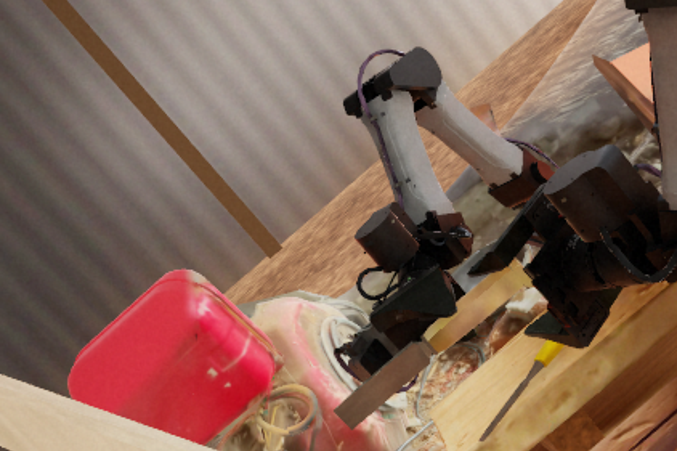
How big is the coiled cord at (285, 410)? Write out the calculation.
True size ≈ 8.7 cm
Opposite edges: (278, 434), (295, 383)
Apparent size = √((295 − 278)² + (434 − 383)²) = 54 px
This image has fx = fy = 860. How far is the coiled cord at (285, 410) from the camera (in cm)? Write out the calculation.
Distance = focal length × true size ÷ apparent size = 860 × 8.7 ÷ 54 = 138.6 cm
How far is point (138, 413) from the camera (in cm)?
137.7
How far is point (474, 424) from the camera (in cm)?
111.9
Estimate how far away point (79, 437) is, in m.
0.452
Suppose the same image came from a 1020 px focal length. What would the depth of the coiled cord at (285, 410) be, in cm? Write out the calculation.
Distance = focal length × true size ÷ apparent size = 1020 × 8.7 ÷ 54 = 164.3 cm
